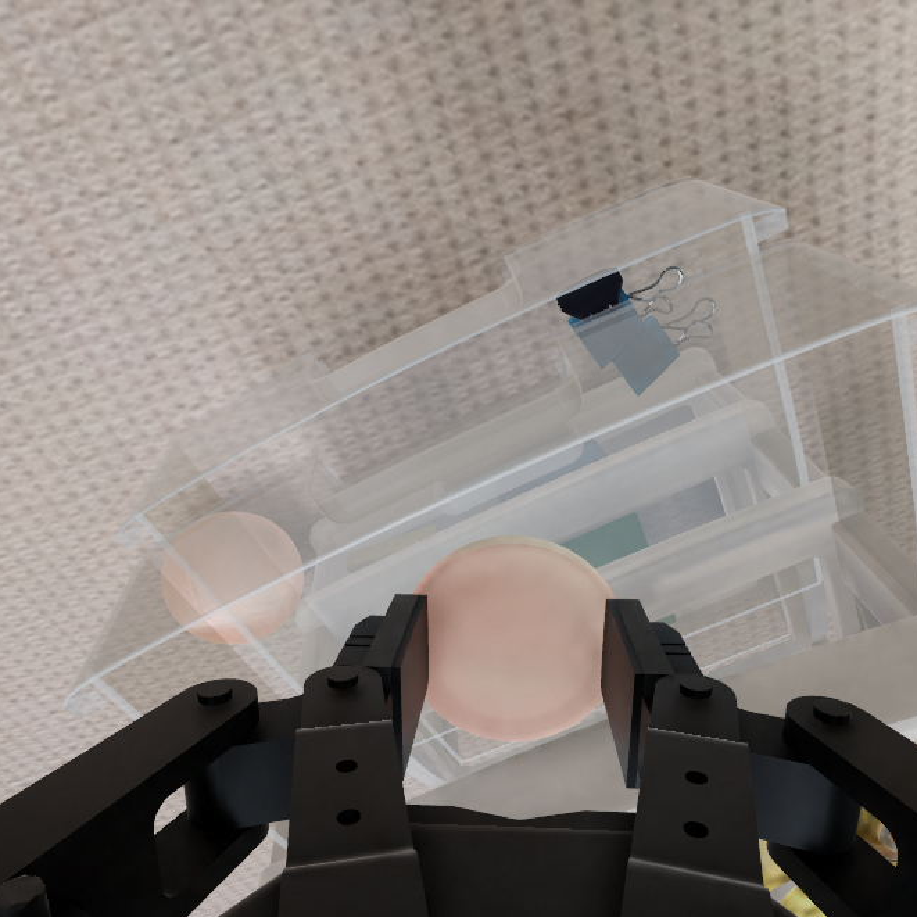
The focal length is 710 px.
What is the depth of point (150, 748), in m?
0.093
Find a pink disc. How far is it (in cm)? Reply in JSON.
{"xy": [480, 645], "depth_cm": 15.6}
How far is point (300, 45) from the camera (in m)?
0.249
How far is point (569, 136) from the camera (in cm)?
27.4
